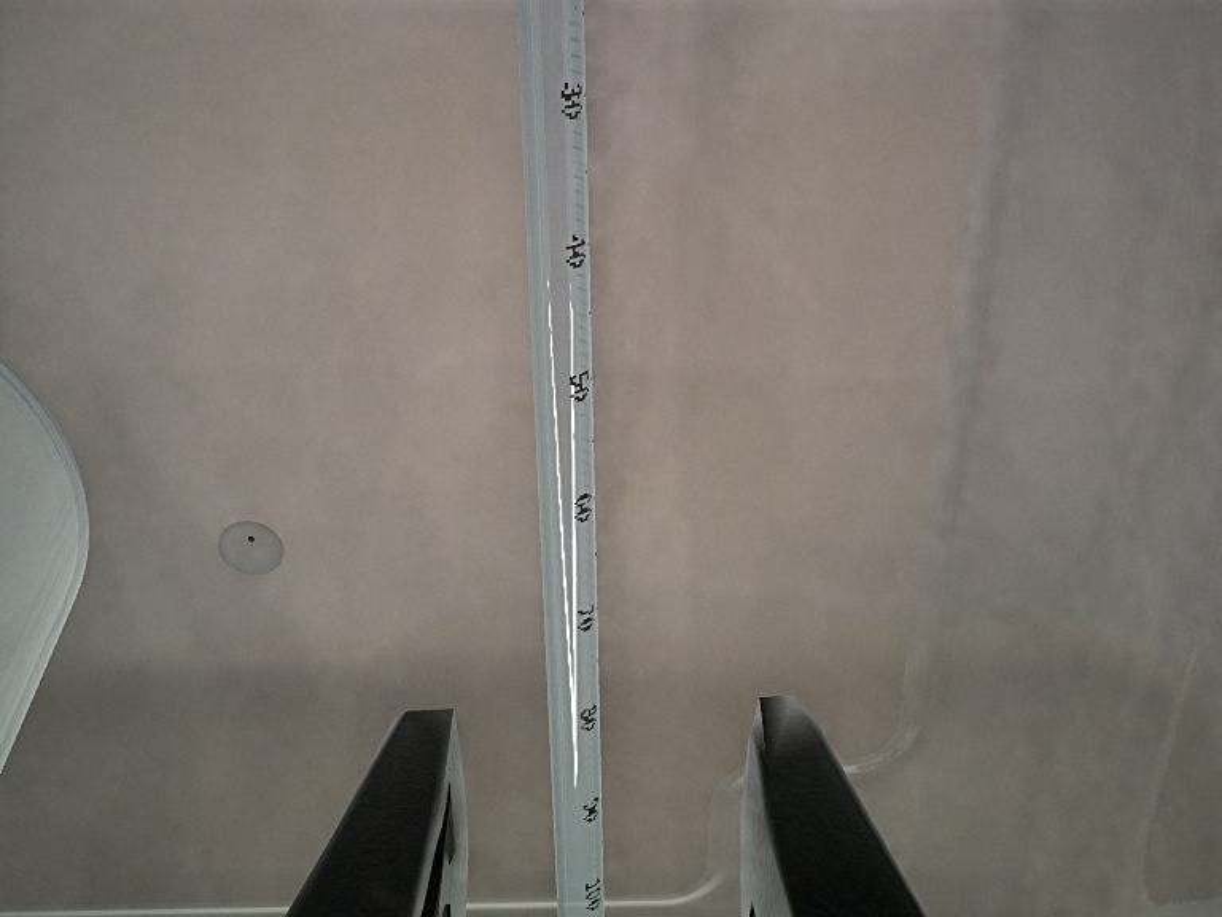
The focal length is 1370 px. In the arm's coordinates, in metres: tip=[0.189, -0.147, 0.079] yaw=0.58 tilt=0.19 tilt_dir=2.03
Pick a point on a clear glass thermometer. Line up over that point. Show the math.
Clear glass thermometer: at (562, 48)
Spot straight below the gripper: (598, 544)
Error right in the image: about -0.003 m
Error up in the image: about 0.049 m
Image right, in the arm's axes = (cos(yaw), sin(yaw)) = (cos(0.58), sin(0.58)) = (0.836, 0.548)
Image up, in the arm's axes = (-sin(yaw), cos(yaw)) = (-0.548, 0.836)
Move = error right * image right + error up * image up = -0.003 * (0.836, 0.548) + 0.049 * (-0.548, 0.836) = (-0.029, 0.039) m
Goal = tip + move = (0.189, -0.147) + (-0.029, 0.039) = (0.160, -0.108) m
Length of the move = sqrt((-0.029)^2 + 0.039^2) = 0.049 m
Already lined up (within 0.02 m)? 0.049 >= 0.02, so no
